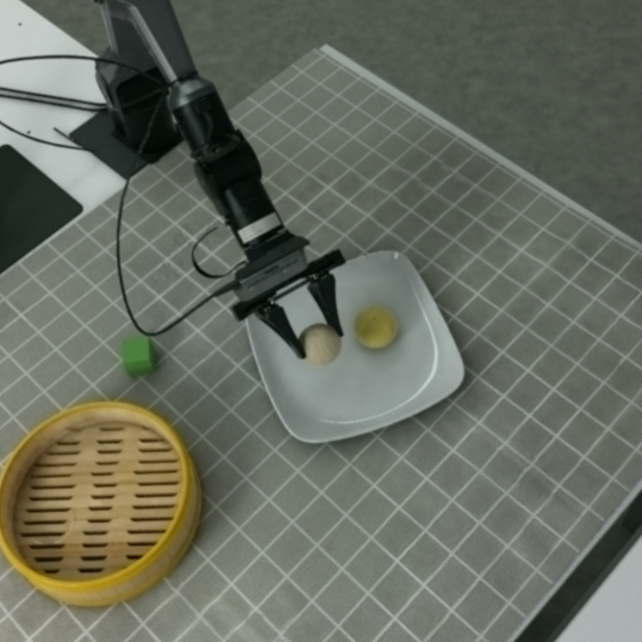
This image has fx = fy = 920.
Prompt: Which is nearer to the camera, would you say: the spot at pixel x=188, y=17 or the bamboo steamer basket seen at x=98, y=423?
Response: Closer: the bamboo steamer basket seen at x=98, y=423

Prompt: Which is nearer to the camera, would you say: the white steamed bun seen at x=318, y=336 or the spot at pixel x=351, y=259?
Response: Closer: the white steamed bun seen at x=318, y=336

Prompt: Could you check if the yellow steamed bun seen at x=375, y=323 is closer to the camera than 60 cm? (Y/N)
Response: N

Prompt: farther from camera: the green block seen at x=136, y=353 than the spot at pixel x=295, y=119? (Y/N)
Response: N

